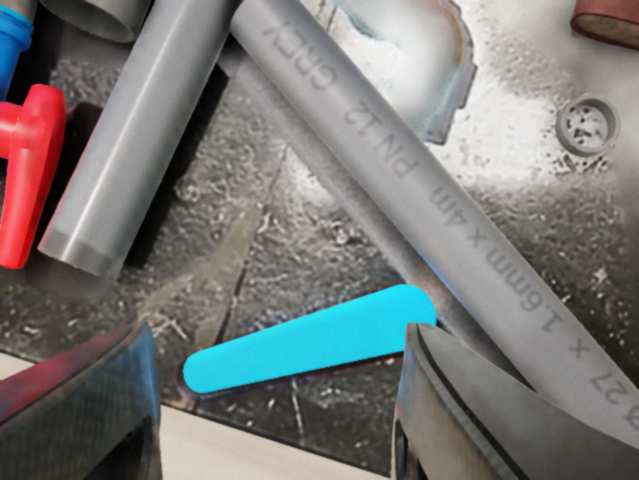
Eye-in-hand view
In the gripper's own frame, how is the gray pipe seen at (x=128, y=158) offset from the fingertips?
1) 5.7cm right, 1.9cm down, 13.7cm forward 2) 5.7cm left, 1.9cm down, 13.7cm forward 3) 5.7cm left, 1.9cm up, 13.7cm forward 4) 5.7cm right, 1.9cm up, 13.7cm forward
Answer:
2)
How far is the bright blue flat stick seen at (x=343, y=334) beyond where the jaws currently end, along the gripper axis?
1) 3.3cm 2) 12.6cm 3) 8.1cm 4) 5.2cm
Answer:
2)
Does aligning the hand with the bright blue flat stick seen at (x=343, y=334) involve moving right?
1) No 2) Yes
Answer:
2)
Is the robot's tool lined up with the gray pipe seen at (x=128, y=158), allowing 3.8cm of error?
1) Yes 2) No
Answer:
2)
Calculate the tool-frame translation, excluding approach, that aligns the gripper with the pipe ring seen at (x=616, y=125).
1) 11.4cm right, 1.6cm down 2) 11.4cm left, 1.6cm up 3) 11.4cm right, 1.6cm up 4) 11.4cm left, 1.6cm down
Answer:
1)
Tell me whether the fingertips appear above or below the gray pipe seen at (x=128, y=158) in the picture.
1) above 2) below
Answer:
2)
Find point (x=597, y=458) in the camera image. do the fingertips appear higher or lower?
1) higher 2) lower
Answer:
1)
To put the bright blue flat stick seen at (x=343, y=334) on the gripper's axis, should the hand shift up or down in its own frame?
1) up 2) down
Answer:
2)
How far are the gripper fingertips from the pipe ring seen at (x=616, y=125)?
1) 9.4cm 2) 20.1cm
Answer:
2)
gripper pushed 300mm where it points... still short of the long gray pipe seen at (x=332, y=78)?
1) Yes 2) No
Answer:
2)
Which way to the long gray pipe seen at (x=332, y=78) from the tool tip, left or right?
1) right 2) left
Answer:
1)
